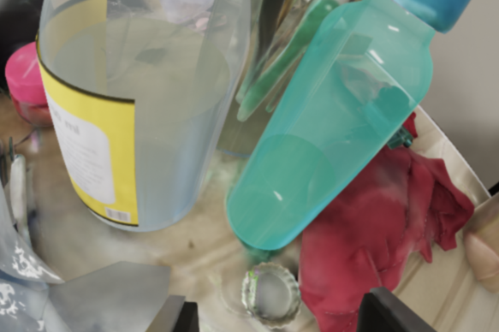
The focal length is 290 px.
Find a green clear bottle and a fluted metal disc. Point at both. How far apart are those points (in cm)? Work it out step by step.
Green clear bottle: pixel (340, 99), depth ≈ 7.4 cm
Fluted metal disc: pixel (265, 302), depth ≈ 12.1 cm
Gap in the image plane ≈ 8.8 cm
Depth gap = 12.1 − 7.4 = 4.7 cm
Total distance = √(gap in the image plane² + depth gap²) = √(8.8² + 4.7²) = 10.0 cm
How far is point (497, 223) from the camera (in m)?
0.159
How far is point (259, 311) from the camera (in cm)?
11.7
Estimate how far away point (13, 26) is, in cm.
18.0
